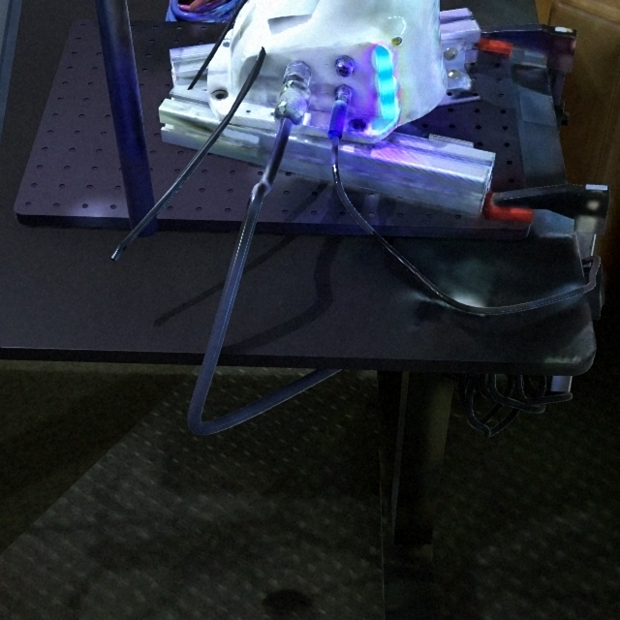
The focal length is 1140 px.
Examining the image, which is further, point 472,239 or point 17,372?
point 17,372

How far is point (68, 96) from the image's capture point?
1.117 m

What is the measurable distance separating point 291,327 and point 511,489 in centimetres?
87.2

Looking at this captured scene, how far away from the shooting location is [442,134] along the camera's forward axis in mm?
1079

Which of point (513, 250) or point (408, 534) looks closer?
point (513, 250)

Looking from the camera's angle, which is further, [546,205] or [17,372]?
[17,372]

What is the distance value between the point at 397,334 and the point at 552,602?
80.0cm

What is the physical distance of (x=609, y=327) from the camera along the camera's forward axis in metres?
1.921

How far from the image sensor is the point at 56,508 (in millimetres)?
1684

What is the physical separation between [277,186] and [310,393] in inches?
32.97

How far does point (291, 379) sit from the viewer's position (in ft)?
6.066

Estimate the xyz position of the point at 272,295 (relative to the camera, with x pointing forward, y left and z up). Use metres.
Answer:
(0.954, 0.031, 0.012)

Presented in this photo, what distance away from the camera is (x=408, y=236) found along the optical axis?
100.3cm

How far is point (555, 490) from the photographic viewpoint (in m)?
1.700

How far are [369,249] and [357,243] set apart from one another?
0.48 inches

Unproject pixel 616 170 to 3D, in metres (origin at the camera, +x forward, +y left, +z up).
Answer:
(1.526, -0.411, 0.186)

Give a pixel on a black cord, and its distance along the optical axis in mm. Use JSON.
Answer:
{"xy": [372, 233], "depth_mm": 948}

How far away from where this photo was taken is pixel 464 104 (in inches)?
43.72
